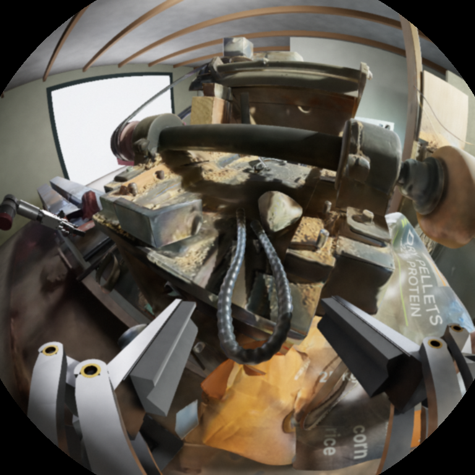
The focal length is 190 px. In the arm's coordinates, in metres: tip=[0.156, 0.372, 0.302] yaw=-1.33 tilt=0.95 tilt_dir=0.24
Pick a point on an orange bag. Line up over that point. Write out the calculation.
Orange bag: pixel (224, 419)
Where the gripper would land: (245, 374)
Error right in the image ≈ -0.036 m
Error up in the image ≈ -0.081 m
Image right, in the arm's axes = (cos(yaw), sin(yaw)) = (cos(-1.33), sin(-1.33)) = (0.238, -0.971)
Image up, in the arm's axes = (-sin(yaw), cos(yaw)) = (0.971, 0.238)
Move = error right * image right + error up * image up = -0.036 * (0.238, -0.971) + (-0.081) * (0.971, 0.238) = (-0.087, 0.016) m
Goal = tip + move = (0.156, 0.372) + (-0.087, 0.016) = (0.069, 0.388) m
Length of the move = sqrt((-0.087)^2 + 0.016^2) = 0.088 m
Lined up before moving (within 0.02 m)? 0.088 >= 0.02, so no
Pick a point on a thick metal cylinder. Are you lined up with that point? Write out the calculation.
Thick metal cylinder: pixel (325, 152)
Where the gripper would land: (245, 374)
Error right in the image ≈ 0.087 m
Error up in the image ≈ 0.146 m
Image right, in the arm's axes = (cos(yaw), sin(yaw)) = (cos(-1.33), sin(-1.33)) = (0.238, -0.971)
Image up, in the arm's axes = (-sin(yaw), cos(yaw)) = (0.971, 0.238)
Move = error right * image right + error up * image up = 0.087 * (0.238, -0.971) + 0.146 * (0.971, 0.238) = (0.162, -0.050) m
Goal = tip + move = (0.156, 0.372) + (0.162, -0.050) = (0.318, 0.322) m
Length of the move = sqrt(0.162^2 + (-0.050)^2) = 0.170 m
Lined up (within 0.02 m)? 0.170 >= 0.02, so no
